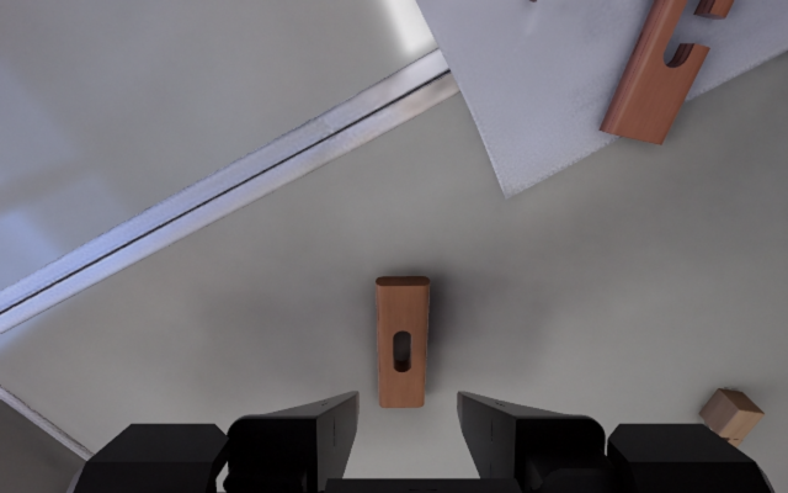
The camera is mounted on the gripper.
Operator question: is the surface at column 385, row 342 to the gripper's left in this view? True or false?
true
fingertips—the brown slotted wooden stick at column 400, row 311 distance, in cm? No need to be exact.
About 4 centimetres straight-line.
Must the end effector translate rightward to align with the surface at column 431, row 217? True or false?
true
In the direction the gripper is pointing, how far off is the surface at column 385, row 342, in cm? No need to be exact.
I'd say 3 centimetres.
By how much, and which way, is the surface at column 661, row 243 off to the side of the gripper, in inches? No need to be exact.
Just about 5 inches to the right.
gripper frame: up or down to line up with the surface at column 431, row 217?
Shift up.
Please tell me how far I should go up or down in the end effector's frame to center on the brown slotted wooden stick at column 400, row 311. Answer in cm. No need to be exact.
Go 4 centimetres up.
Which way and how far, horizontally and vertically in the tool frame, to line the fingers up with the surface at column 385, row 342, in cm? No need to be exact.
It's 1 centimetre to the left and 2 centimetres up in the gripper's frame.
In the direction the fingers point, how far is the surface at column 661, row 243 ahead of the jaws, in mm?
Looks like 20 millimetres.
